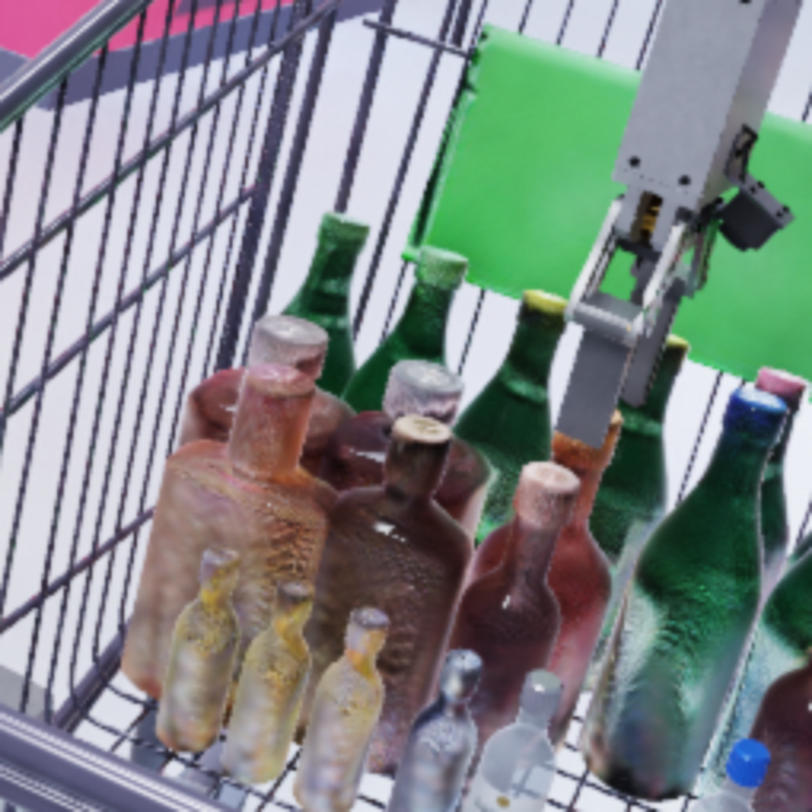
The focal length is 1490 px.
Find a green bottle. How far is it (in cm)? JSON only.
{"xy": [651, 714], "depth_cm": 72.6}
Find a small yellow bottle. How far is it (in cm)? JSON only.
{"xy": [326, 765], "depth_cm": 65.9}
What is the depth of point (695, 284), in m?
0.718
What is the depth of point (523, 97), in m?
0.869
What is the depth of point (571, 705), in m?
0.742
